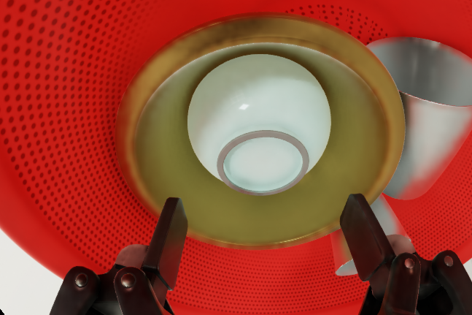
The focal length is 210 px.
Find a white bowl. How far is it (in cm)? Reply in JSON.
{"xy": [280, 136], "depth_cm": 12.4}
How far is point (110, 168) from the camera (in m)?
0.121
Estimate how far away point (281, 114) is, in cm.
12.7
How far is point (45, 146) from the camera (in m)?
0.063
